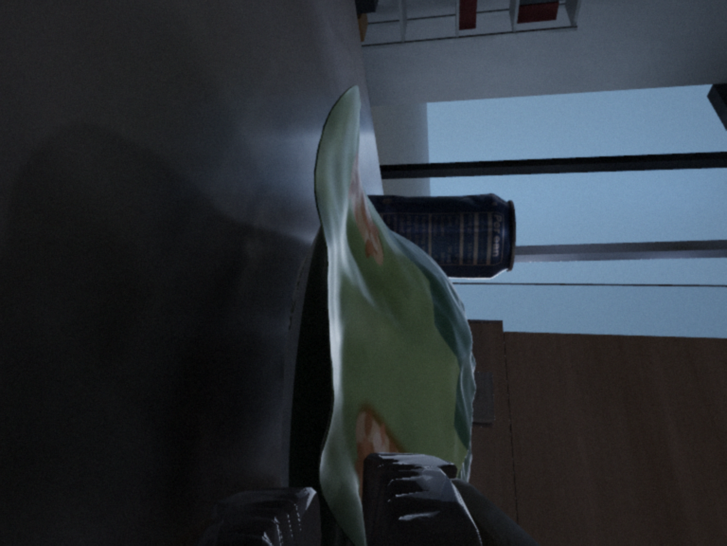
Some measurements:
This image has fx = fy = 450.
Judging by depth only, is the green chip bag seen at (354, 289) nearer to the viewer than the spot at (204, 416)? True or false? True.
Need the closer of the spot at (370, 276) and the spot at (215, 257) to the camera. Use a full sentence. In this photo, of the spot at (370, 276) and the spot at (215, 257), the one closer to the camera is the spot at (370, 276).
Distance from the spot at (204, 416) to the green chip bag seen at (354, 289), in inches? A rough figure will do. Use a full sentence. The green chip bag seen at (354, 289) and the spot at (204, 416) sit about 3 inches from each other.
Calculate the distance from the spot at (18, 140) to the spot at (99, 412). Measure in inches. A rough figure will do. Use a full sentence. As the crow flies, the spot at (18, 140) to the spot at (99, 412) is 2 inches.
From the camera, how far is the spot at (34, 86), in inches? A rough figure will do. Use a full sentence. The spot at (34, 86) has a depth from the camera of 3 inches.
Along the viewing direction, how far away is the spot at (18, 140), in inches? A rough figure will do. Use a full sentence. The photo places the spot at (18, 140) at a depth of 3 inches.
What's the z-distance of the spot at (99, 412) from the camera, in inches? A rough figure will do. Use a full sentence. The z-distance from the camera to the spot at (99, 412) is 4 inches.
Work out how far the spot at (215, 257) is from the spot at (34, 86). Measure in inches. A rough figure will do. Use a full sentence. distance from the spot at (215, 257) to the spot at (34, 86) is roughly 3 inches
